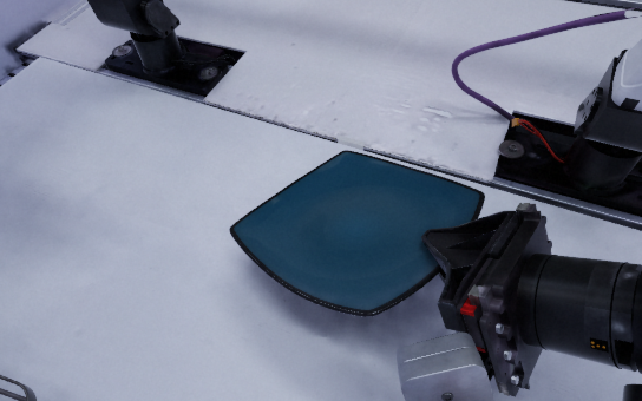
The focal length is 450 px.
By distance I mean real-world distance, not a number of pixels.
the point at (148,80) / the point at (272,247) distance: 44.0 cm.
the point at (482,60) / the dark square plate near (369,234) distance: 40.1 cm.
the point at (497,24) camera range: 71.2 cm.
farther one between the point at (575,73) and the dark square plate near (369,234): The point at (575,73).
